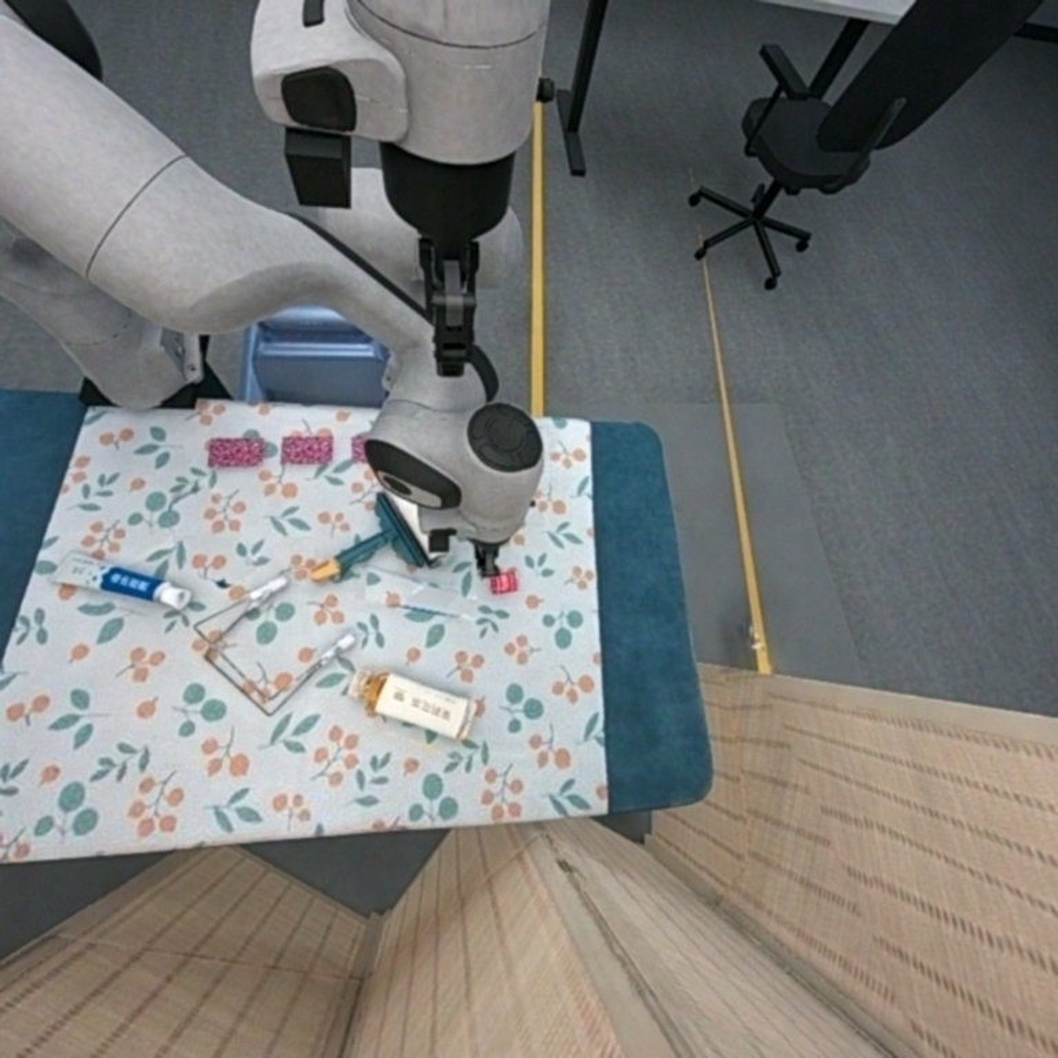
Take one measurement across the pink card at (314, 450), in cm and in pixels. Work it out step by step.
Actual size ≈ 8.8 cm
Edges: (281, 450), (333, 450)
Size in pixels = 333 - 281 = 52 px
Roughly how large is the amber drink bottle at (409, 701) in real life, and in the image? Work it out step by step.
Actual size ≈ 16.9 cm
Edges: (362, 685), (470, 722)
Size in pixels = sqrt((470 - 362)^2 + (722 - 685)^2) = 114 px
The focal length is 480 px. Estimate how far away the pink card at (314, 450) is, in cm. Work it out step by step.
Depth = focal length * actual size / size in pixels = 480 * 8.8 / 52 = 81.2 cm
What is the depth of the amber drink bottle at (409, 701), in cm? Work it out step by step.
Depth = focal length * actual size / size in pixels = 480 * 16.9 / 114 = 71.2 cm
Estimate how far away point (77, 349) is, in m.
0.70
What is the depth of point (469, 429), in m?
0.42
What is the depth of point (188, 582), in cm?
75.4
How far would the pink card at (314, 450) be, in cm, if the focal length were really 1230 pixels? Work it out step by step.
Depth = focal length * actual size / size in pixels = 1230 * 8.8 / 52 = 208.2 cm
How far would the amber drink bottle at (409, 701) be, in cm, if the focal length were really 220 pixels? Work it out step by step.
Depth = focal length * actual size / size in pixels = 220 * 16.9 / 114 = 32.6 cm
